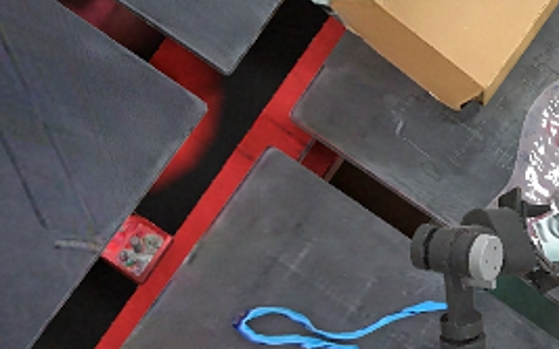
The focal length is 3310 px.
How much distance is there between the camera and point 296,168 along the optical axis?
454.9 cm

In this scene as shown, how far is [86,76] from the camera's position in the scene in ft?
15.083

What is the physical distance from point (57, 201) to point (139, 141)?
0.460 ft

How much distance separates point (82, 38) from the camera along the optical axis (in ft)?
15.123

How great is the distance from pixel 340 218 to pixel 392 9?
1.021ft

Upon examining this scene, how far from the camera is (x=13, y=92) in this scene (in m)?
4.599

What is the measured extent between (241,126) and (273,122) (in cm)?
7.7

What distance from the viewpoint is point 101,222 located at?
455.1 cm

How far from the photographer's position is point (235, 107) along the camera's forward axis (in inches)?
184.06

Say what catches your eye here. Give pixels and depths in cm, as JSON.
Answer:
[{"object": "blue strap", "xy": [239, 322], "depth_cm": 449.9}]

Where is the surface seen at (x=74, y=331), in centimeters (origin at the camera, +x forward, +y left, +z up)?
(462.0, 28.7, -21.9)

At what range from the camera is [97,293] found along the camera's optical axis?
4.630m

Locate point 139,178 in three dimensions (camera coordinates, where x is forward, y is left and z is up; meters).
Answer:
(4.561, 0.193, -0.006)

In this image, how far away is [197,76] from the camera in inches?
184.59
